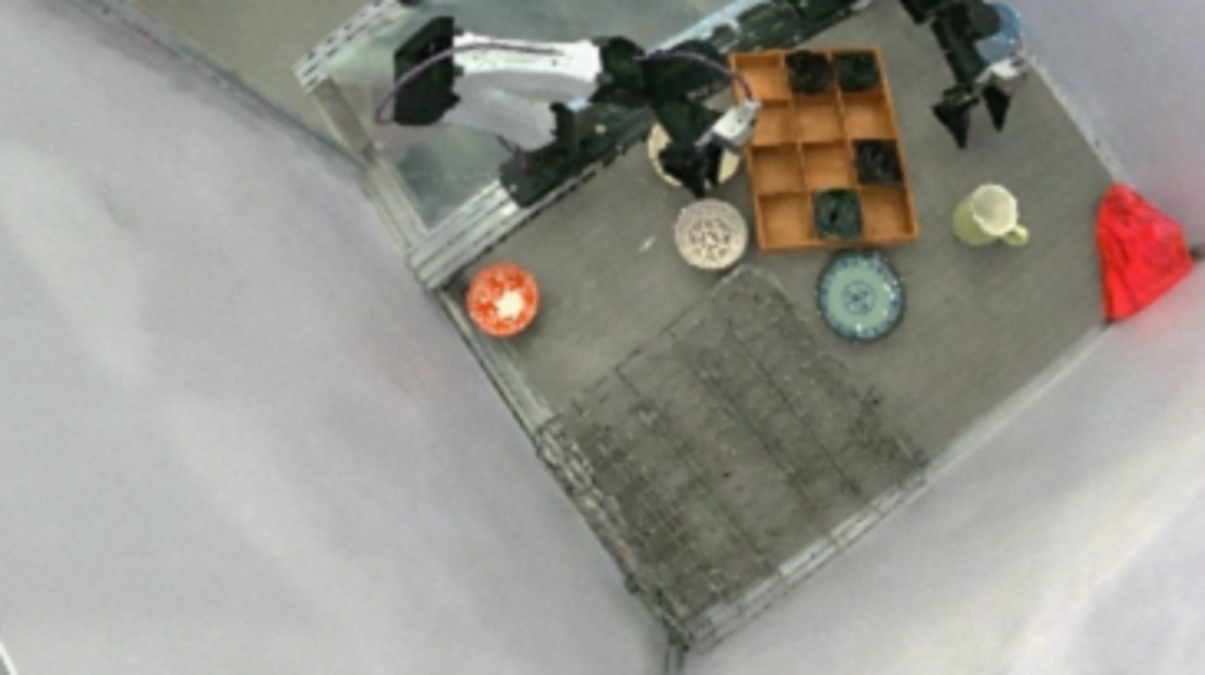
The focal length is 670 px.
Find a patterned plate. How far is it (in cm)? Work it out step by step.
Pixel: (862, 289)
Endpoints: (827, 263), (895, 330)
Size in pixels = √((895 - 827)² + (330 - 263)²) = 95 px
True size ≈ 15.4 cm
Depth = focal length · true size / size in pixels = 670 · 15.4 / 95 = 108.6 cm
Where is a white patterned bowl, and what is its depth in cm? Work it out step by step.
Pixel: (700, 239)
Endpoints: (678, 218), (744, 251)
Size in pixels = √((744 - 678)² + (251 - 218)²) = 74 px
True size ≈ 11.6 cm
Depth = focal length · true size / size in pixels = 670 · 11.6 / 74 = 105.0 cm
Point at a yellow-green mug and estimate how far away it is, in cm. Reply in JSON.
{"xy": [998, 216], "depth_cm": 95.8}
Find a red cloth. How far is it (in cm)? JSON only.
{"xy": [1140, 243], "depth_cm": 92.9}
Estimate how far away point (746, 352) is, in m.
1.060
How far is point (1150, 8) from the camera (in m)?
0.687
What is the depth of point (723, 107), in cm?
105.0
